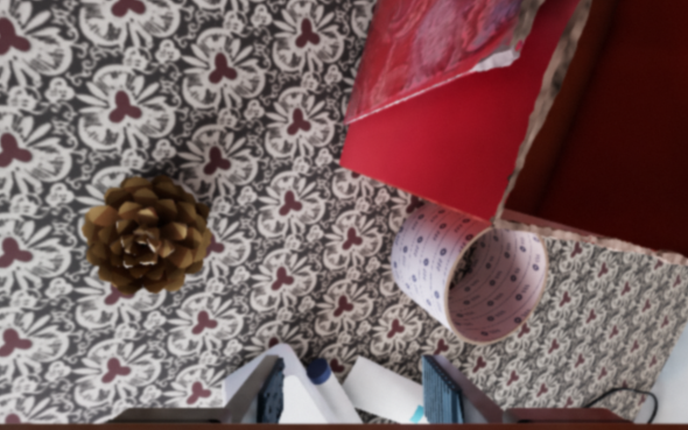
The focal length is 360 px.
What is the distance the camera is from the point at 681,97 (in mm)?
222

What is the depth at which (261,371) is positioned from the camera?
0.442ft

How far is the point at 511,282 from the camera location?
0.804 feet

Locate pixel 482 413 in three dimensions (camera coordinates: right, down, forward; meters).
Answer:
(0.038, 0.055, 0.101)

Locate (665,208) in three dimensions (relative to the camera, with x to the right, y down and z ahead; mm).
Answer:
(192, -5, 218)

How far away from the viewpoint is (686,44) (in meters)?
0.226

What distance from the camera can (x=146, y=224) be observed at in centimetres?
13.7

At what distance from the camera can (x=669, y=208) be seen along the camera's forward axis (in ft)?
0.709

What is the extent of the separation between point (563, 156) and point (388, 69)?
18.5 centimetres

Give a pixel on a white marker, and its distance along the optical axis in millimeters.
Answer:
(328, 385), 232 millimeters

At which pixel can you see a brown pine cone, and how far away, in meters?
(166, 241), 0.135 meters

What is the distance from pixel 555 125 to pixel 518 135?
0.202m

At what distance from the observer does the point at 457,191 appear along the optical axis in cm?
12.5

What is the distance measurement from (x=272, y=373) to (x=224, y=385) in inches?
4.10

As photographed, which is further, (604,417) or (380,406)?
(380,406)

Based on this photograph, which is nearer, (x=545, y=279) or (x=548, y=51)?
(x=548, y=51)

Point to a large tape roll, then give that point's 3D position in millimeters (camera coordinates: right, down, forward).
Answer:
[510,302], at (109, 57, 240)

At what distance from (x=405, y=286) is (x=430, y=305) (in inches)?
1.13

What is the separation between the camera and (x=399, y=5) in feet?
0.577
